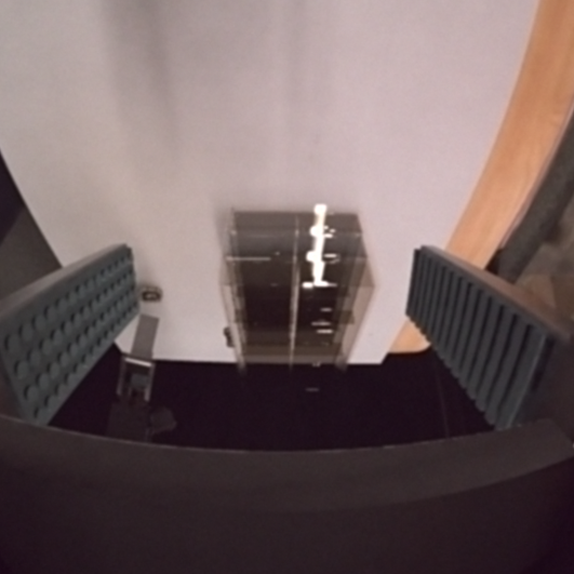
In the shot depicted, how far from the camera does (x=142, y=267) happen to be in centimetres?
38.8

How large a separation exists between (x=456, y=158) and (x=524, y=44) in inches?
5.21

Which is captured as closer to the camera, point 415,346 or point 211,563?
point 211,563

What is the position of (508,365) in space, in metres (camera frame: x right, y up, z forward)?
(0.040, -0.014, 0.049)

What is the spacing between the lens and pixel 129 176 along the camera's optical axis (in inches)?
11.23

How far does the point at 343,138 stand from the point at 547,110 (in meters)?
0.23

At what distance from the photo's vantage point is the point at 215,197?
0.31 meters

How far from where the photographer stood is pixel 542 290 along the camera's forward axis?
1.25 metres

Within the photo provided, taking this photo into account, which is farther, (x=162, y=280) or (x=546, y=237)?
(x=546, y=237)

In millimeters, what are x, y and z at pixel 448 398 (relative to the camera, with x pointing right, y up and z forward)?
(805, -548, 1444)

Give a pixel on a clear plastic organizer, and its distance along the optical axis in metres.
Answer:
(282,285), 0.258 metres

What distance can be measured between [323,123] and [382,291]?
247mm

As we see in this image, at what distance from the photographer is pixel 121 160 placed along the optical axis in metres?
0.27

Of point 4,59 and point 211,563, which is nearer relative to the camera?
point 211,563

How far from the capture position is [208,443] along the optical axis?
127.5cm

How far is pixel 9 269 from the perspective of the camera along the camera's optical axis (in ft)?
4.17

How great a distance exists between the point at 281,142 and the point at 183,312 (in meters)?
0.30

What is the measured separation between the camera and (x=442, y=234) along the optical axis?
346 mm
